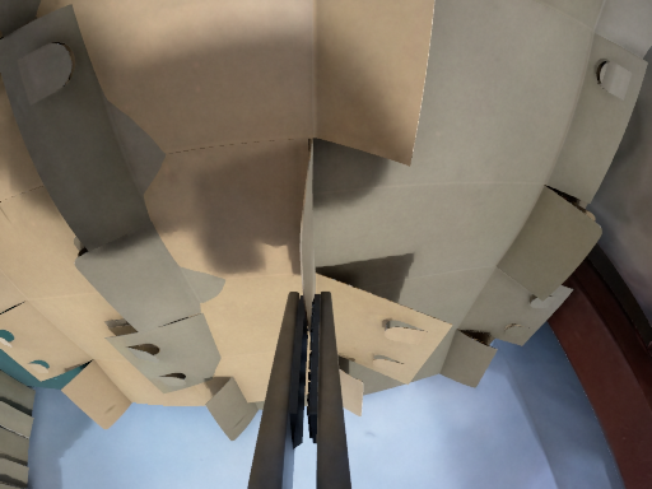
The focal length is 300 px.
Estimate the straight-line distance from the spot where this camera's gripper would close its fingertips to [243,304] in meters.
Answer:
0.096

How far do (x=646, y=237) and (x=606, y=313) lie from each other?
97 mm

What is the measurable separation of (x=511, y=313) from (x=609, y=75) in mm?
237

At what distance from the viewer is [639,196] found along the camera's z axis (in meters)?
0.122

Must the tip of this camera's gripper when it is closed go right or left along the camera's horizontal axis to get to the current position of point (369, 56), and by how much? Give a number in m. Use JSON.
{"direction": "right", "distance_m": 0.020}

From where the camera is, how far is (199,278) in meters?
0.171

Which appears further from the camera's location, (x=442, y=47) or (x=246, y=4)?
(x=442, y=47)

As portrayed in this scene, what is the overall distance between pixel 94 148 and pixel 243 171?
0.067 m

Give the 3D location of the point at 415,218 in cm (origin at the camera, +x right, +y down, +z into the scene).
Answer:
(5.3, -1.5, 16.9)

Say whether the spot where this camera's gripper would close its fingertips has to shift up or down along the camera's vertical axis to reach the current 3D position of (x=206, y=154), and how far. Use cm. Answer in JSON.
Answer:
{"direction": "up", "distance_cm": 6.6}

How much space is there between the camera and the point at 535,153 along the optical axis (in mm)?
144

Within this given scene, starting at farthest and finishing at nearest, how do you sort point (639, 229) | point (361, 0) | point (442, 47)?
point (639, 229), point (442, 47), point (361, 0)

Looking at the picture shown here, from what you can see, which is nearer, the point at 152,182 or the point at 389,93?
the point at 389,93

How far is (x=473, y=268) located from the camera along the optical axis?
0.741ft

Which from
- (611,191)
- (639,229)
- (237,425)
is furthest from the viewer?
(237,425)

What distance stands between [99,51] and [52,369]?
1.037 feet

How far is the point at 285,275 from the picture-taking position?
18.0 centimetres

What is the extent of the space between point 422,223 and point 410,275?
0.056 m

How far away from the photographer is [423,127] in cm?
12.6

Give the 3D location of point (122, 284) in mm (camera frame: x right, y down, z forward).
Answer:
(-119, 23, 145)

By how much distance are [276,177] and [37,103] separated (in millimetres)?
109

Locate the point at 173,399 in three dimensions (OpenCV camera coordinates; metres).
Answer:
(-0.172, 0.175, 0.274)

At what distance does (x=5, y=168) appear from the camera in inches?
3.30

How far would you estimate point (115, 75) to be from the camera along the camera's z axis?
0.079m

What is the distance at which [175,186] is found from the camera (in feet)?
0.398

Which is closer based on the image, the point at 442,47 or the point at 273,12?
the point at 273,12

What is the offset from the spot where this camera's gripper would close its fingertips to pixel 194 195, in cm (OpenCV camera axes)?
(-5.5, -5.1, 0.9)
